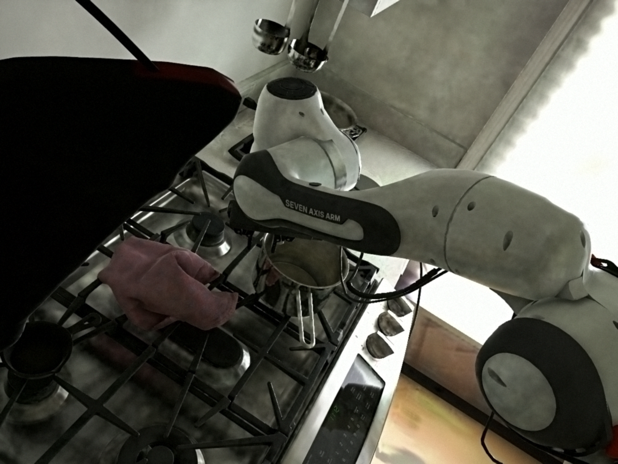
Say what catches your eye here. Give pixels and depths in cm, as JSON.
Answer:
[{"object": "hanging ladle", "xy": [299, 60], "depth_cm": 98.5}, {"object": "pink cloth", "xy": [179, 277], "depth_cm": 89.1}, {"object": "small black pan", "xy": [35, 352], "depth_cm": 78.3}]

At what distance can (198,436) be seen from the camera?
86.4 cm

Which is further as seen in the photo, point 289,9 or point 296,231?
point 289,9

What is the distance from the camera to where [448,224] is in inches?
20.86

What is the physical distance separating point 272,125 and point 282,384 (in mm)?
500

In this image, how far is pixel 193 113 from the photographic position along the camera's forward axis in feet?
1.23

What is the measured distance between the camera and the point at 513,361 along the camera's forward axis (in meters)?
0.44

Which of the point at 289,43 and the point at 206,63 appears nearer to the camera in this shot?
the point at 289,43

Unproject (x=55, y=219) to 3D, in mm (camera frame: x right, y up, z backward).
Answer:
(-188, 9, -399)

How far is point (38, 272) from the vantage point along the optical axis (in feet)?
1.42

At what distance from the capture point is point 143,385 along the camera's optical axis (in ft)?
2.92

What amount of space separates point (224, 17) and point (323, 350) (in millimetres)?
775

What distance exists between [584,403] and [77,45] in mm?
836

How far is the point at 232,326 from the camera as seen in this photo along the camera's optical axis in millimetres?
1048

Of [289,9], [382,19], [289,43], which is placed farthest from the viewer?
[382,19]

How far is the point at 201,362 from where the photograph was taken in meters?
0.95

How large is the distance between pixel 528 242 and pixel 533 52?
1283 millimetres

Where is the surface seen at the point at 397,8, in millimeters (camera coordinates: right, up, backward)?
(270, 683, -1647)
